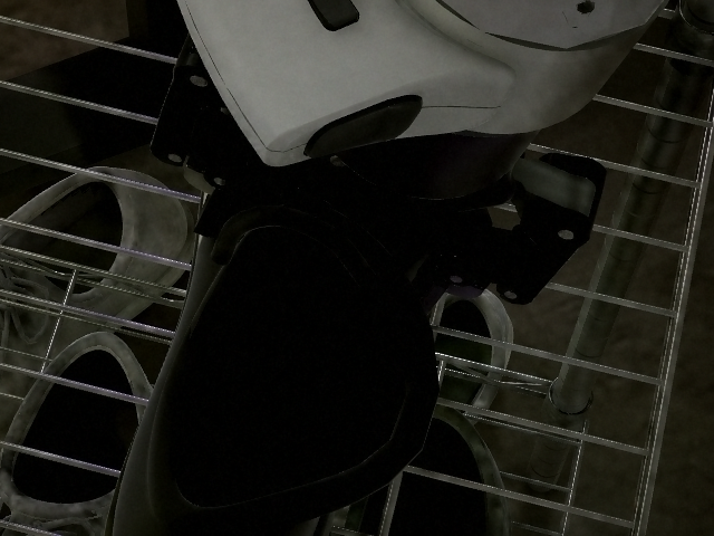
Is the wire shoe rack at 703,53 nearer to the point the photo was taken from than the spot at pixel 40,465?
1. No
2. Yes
2

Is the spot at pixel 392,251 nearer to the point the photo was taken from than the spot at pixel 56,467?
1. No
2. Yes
2

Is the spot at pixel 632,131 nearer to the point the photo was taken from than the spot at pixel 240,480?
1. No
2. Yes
1

